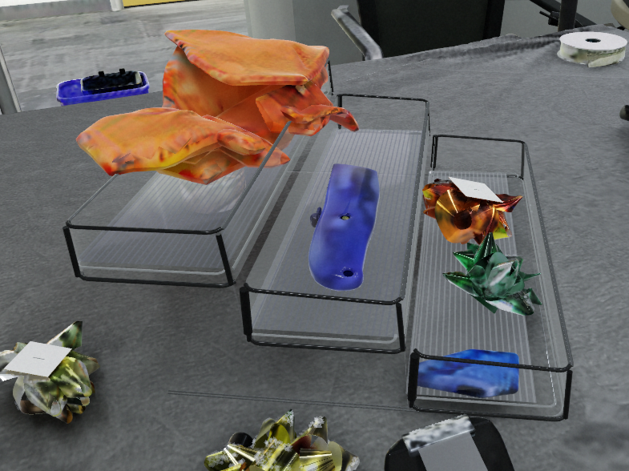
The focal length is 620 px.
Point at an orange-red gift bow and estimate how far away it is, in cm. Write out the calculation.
Location: (473, 210)
Edges: (424, 204), (507, 220)
Span in the image = sqrt((507 - 424)^2 + (220 - 204)^2) = 85 px
Real span ≈ 5.8 cm
Distance from the camera = focal length * real span / span in the image = 620 * 5.8 / 85 = 42.3 cm
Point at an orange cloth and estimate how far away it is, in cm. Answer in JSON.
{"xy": [232, 94], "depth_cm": 42.5}
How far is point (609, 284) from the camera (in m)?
0.39
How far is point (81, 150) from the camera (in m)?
0.58
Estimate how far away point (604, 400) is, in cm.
31.1
